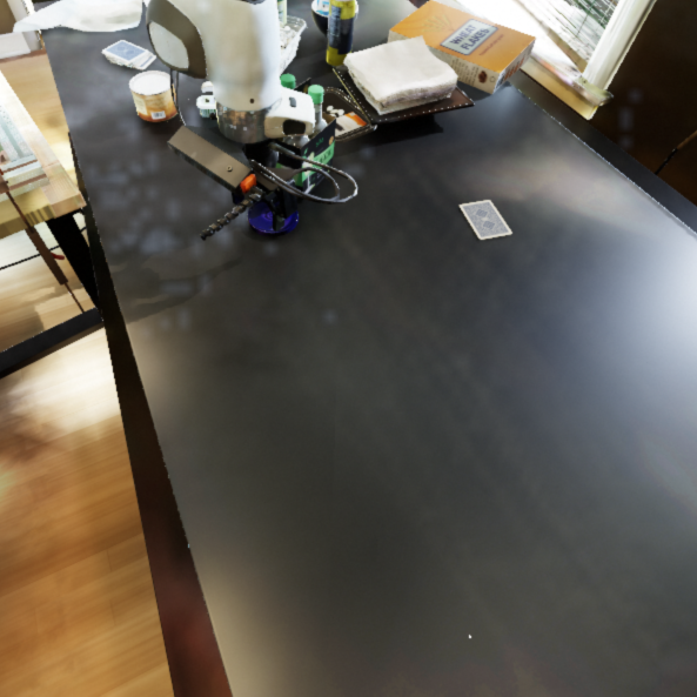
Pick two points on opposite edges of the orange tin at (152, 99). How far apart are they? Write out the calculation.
True size ≈ 10.6 cm
Edge pixels: (147, 71), (157, 121)
Size in the image = sqrt((157 - 147)^2 + (121 - 71)^2) = 51 px
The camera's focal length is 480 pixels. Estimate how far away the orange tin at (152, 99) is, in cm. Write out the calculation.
Depth = focal length * true size / size in the image = 480 * 10.6 / 51 = 99.8 cm
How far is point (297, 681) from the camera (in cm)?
48.1
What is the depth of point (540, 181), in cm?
91.4
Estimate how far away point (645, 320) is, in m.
0.738
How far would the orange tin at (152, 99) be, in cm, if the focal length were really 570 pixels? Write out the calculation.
Depth = focal length * true size / size in the image = 570 * 10.6 / 51 = 118.5 cm
